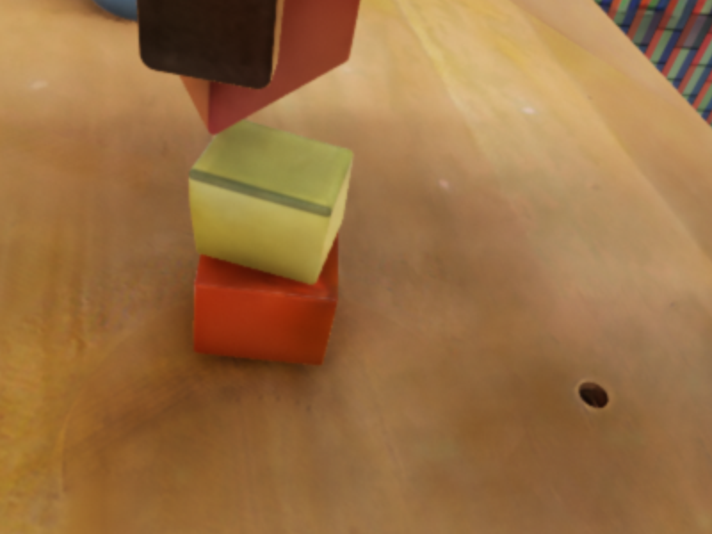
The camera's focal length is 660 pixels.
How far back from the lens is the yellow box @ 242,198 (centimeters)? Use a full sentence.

The distance between the camera and the yellow box @ 242,198 comes out to 15.4 centimeters.

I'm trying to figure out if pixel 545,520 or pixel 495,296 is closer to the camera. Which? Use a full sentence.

Weighing pixel 545,520 against pixel 495,296 for camera distance, the nearer is pixel 545,520.

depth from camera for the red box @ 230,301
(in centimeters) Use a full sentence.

Looking through the camera, the red box @ 230,301 is about 17.3 centimeters away.

